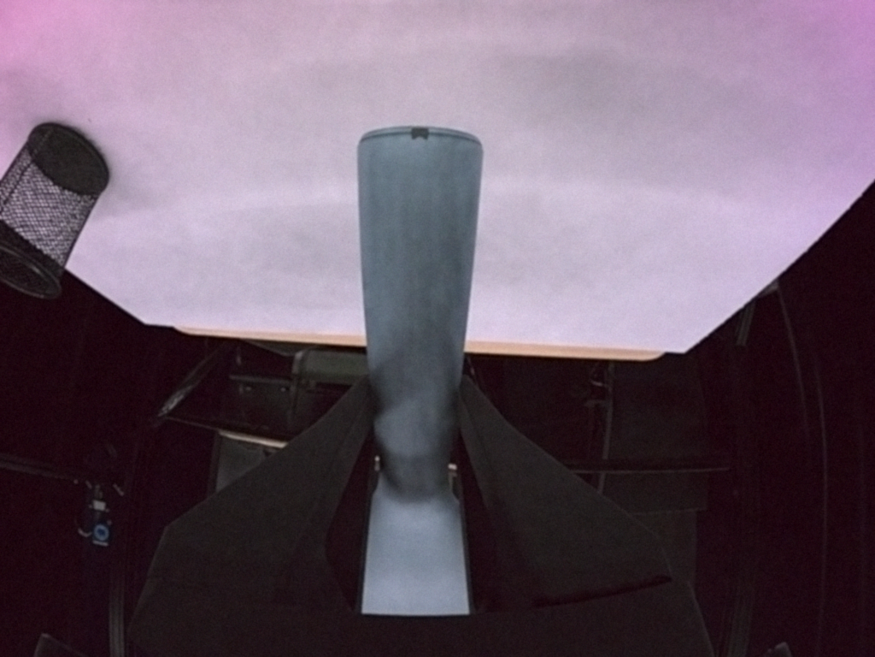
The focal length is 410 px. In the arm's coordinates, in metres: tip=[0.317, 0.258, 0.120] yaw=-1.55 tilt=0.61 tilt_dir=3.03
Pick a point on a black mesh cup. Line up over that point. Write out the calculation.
Black mesh cup: pixel (56, 150)
Going straight down, the gripper lands at: (451, 87)
Gap right in the picture ~ -0.289 m
Gap up in the picture ~ -0.016 m
Picture right, in the arm's axes = (cos(yaw), sin(yaw)) = (cos(-1.55), sin(-1.55)) = (0.021, -1.000)
Picture up, in the arm's axes = (-sin(yaw), cos(yaw)) = (1.000, 0.021)
Move = gap right * picture right + gap up * picture up = -0.289 * (0.021, -1.000) + (-0.016) * (1.000, 0.021) = (-0.022, 0.289) m
Goal = tip + move = (0.317, 0.258) + (-0.022, 0.289) = (0.295, 0.547) m
Length of the move = sqrt((-0.022)**2 + 0.289**2) = 0.290 m
Lined up to begin with (within 0.02 m)? 0.290 >= 0.02, so no
